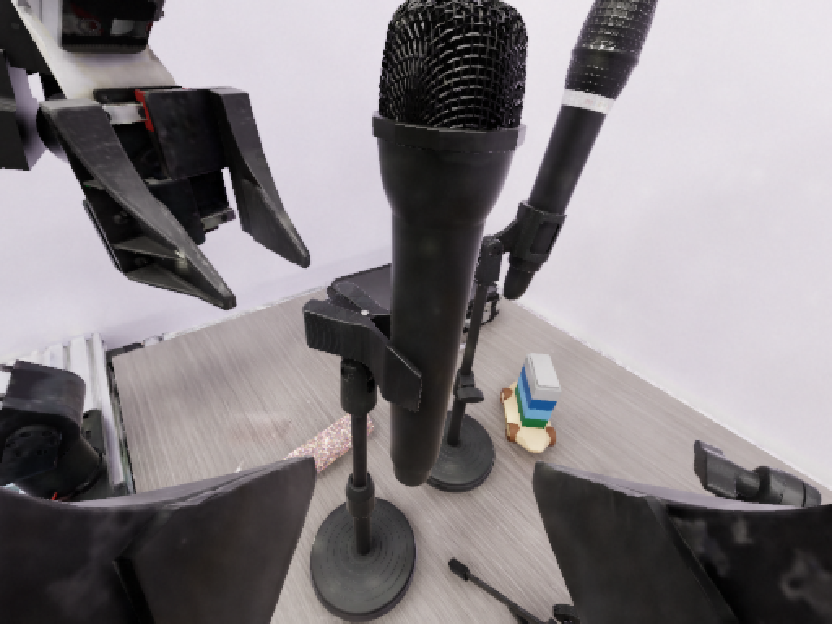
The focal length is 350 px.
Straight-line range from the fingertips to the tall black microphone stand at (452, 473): 36 cm.
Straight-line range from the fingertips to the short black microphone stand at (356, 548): 31 cm.
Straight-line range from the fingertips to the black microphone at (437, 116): 10 cm.
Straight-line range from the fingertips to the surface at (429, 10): 12 cm.
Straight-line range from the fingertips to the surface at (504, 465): 40 cm.
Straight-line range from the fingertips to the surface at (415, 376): 4 cm.
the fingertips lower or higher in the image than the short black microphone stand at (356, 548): Higher.
